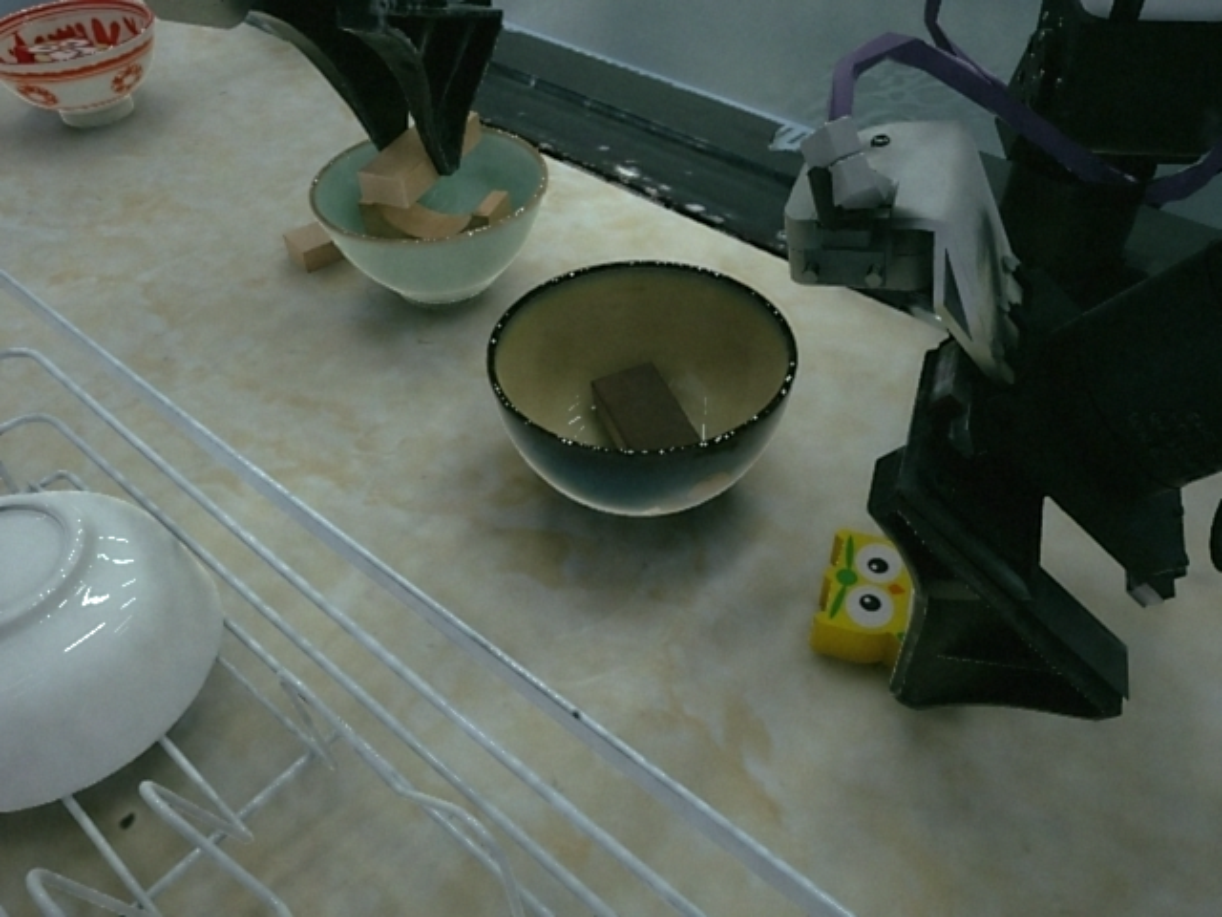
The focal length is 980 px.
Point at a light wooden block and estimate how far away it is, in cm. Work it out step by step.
Position in the image: (392, 169)
Opposite edges: (369, 200), (427, 152)
Apparent size = √((427 - 369)² + (200 - 152)²) = 75 px
Real size ≈ 3.6 cm
Distance from the camera = focal length · real size / apparent size = 980 · 3.6 / 75 = 47.0 cm
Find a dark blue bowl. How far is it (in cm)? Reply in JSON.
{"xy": [743, 388], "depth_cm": 43.2}
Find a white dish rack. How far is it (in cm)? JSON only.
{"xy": [810, 904], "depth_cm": 19.4}
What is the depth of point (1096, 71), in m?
0.382
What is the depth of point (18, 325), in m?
0.533
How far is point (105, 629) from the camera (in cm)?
30.1
